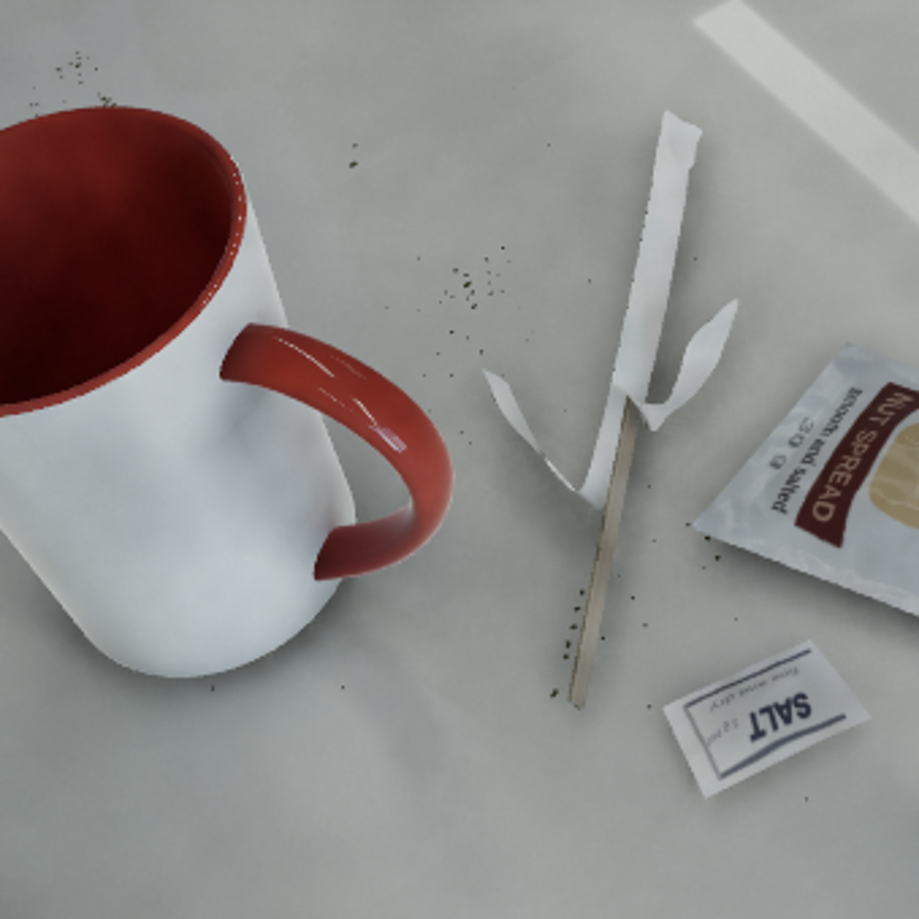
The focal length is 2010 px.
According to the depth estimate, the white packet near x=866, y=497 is 0.462 m from the camera.
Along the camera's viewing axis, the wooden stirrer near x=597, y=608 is 0.464 m out.
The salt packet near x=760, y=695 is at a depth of 0.444 m.
